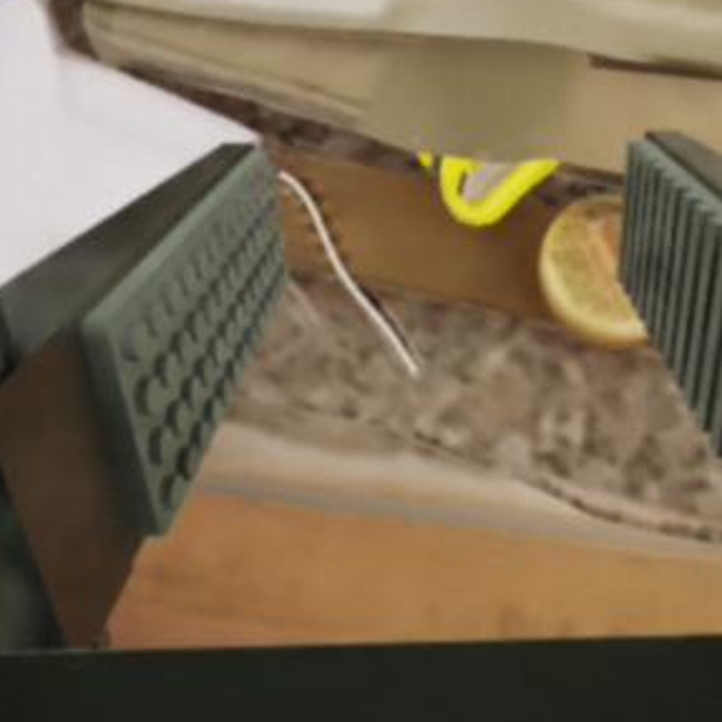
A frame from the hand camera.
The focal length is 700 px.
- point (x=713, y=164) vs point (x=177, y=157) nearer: point (x=713, y=164)
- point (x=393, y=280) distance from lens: 17.5 centimeters
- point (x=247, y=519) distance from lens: 16.9 centimeters
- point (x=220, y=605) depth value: 16.5 centimeters
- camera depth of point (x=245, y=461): 17.5 centimeters
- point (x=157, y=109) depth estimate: 17.5 centimeters
